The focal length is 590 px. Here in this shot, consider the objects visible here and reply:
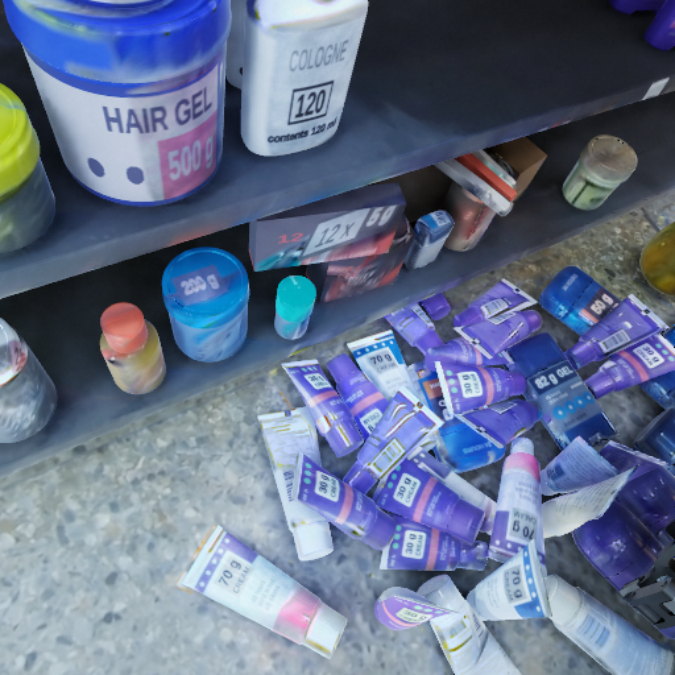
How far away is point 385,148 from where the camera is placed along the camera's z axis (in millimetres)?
346

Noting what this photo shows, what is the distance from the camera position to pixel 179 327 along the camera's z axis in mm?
430

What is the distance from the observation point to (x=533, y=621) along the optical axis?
1.584ft

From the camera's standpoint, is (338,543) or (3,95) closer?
(3,95)

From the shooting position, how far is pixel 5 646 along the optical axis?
1.381 feet

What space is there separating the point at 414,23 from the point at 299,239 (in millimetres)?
170

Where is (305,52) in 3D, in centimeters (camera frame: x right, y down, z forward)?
(-1.5, -13.0, 26.7)

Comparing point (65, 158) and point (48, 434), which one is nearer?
point (65, 158)

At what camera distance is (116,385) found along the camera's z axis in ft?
1.49

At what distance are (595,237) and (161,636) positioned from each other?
1.996 ft

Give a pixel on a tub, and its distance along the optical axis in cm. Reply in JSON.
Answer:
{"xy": [228, 339], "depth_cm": 44.7}

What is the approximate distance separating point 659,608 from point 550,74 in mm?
365

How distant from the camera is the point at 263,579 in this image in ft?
1.47

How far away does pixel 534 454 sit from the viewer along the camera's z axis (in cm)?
55.2

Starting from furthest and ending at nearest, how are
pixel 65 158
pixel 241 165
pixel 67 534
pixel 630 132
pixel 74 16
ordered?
pixel 630 132
pixel 67 534
pixel 241 165
pixel 65 158
pixel 74 16

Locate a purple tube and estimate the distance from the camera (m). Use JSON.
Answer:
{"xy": [626, 323], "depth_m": 0.581}

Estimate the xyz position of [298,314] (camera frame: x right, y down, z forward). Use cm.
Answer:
(-3.0, -1.8, 45.3)

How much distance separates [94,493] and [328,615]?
0.21 meters

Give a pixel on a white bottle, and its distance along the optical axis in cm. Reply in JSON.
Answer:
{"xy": [289, 100], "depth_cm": 29.1}

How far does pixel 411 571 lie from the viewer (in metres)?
0.49
